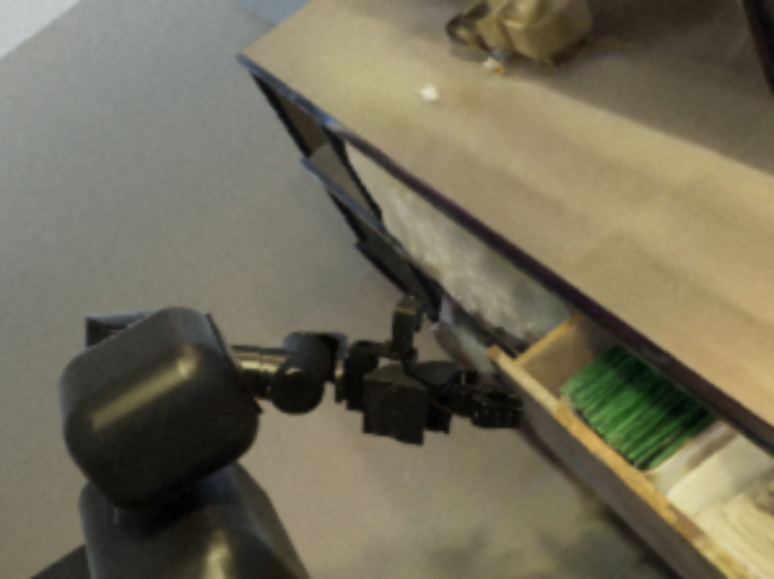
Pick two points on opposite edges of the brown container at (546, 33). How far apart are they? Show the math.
True size ≈ 16.4 cm
Endpoints: (498, 33), (586, 33)
Apparent size = 586 - 498 = 88 px
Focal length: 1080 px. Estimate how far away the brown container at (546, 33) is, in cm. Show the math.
Depth = focal length · true size / apparent size = 1080 · 16.4 / 88 = 201.3 cm
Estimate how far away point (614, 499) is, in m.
1.368
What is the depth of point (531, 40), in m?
1.879
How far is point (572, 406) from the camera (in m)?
1.439
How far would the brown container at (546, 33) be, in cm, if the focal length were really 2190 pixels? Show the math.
Depth = focal length · true size / apparent size = 2190 · 16.4 / 88 = 408.1 cm
